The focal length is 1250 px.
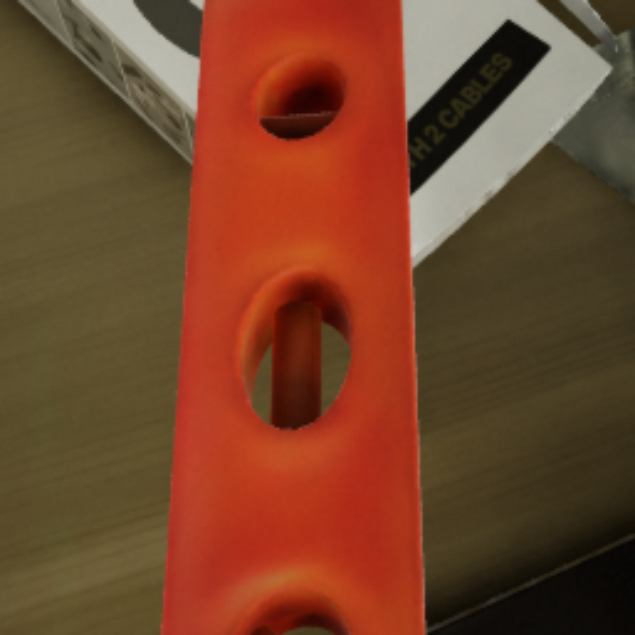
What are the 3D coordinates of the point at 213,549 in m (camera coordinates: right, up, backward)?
(-0.016, -0.037, -0.194)

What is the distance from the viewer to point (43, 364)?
0.443 m

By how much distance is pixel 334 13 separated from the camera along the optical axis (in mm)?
254

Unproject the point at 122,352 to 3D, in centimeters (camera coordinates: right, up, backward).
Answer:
(-7.0, -1.3, -44.7)

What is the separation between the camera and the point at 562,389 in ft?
1.512

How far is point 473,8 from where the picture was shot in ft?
1.392

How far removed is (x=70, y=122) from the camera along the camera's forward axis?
46.4 centimetres

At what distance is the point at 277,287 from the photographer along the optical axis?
8.78 inches

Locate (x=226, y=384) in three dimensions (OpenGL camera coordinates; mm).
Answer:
(-15, -11, -210)

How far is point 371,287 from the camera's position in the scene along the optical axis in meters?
0.218

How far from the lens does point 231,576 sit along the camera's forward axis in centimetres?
19.1

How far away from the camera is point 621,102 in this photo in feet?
1.591
